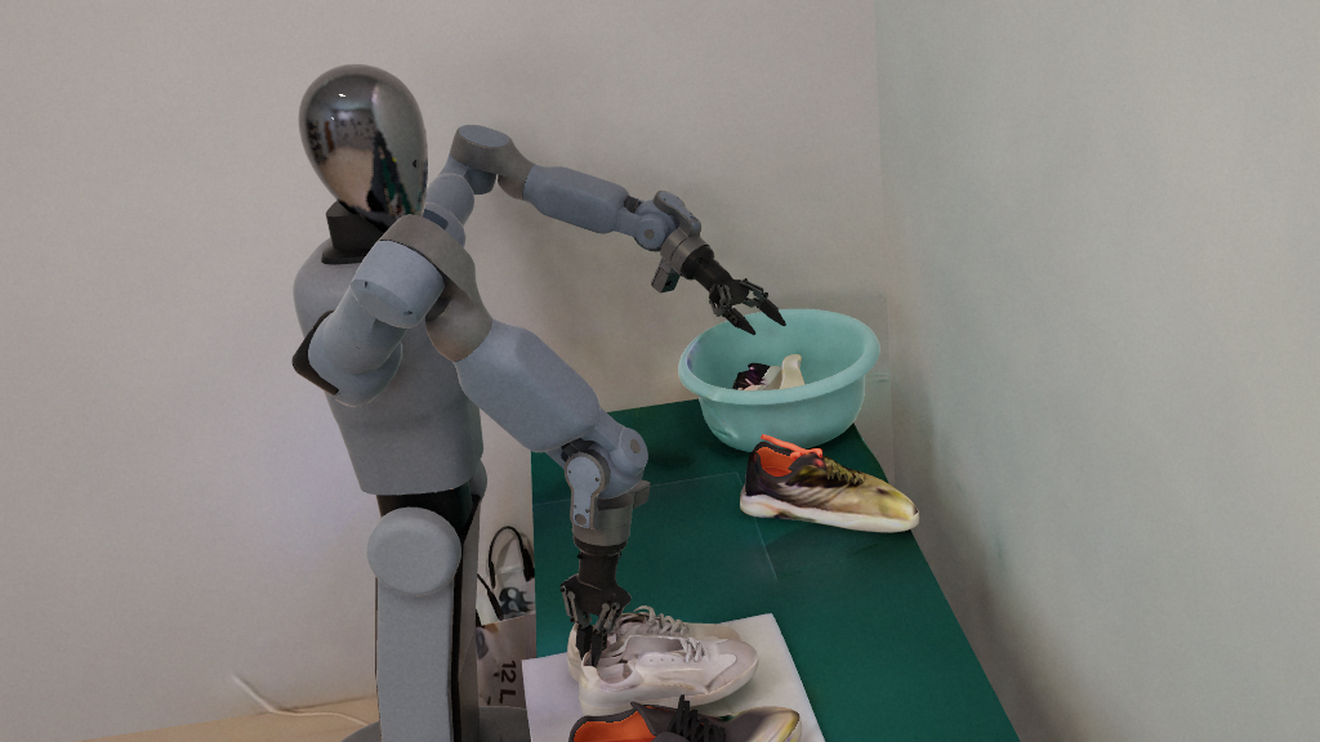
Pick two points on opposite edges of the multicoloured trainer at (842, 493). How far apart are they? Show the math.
Real size ≈ 28.5 cm
Edges: (746, 473), (917, 509)
Size in pixels = √((917 - 746)² + (509 - 473)²) = 175 px
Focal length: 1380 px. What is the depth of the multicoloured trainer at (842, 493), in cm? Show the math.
Depth = focal length · real size / size in pixels = 1380 · 28.5 / 175 = 224.7 cm
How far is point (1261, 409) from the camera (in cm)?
131.4
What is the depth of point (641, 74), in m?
2.636
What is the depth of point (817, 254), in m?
2.826
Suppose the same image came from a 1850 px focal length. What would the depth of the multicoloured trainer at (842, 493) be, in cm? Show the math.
Depth = focal length · real size / size in pixels = 1850 · 28.5 / 175 = 301.3 cm
